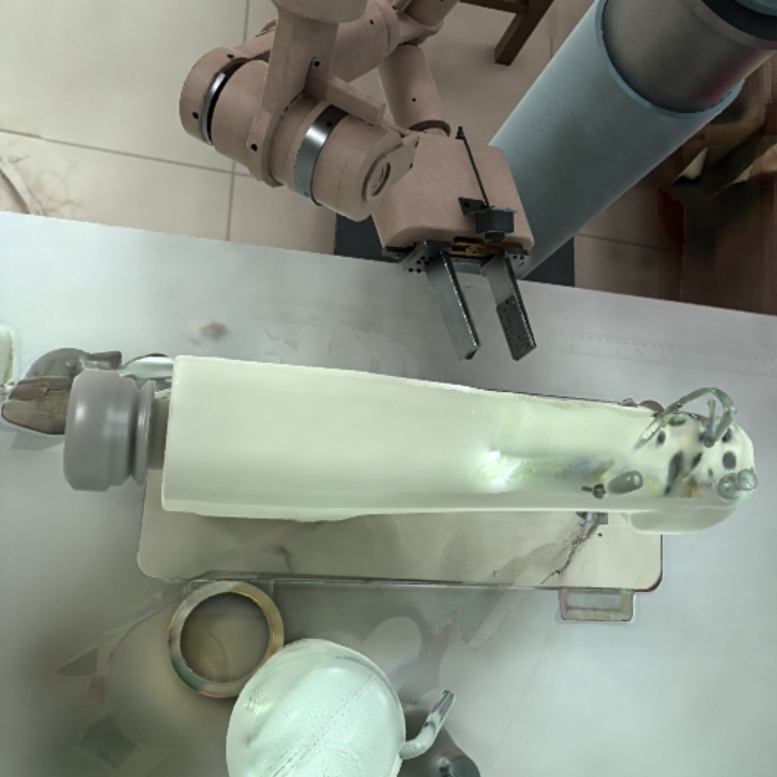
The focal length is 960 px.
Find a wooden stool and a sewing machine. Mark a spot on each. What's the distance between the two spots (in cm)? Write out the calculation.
Wooden stool: pixel (514, 33), depth ≈ 176.7 cm
Sewing machine: pixel (530, 503), depth ≈ 68.5 cm
Gap in the image plane ≈ 72.0 cm
Depth gap = 176.7 - 68.5 = 108.2 cm
Distance = √(gap in the image plane² + depth gap²) = √(72.0² + 108.2²) = 130.0 cm
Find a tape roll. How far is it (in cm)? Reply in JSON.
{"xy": [219, 691], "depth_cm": 76.4}
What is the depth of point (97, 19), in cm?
165.1
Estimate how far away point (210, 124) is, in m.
0.638
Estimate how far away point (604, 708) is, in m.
0.881
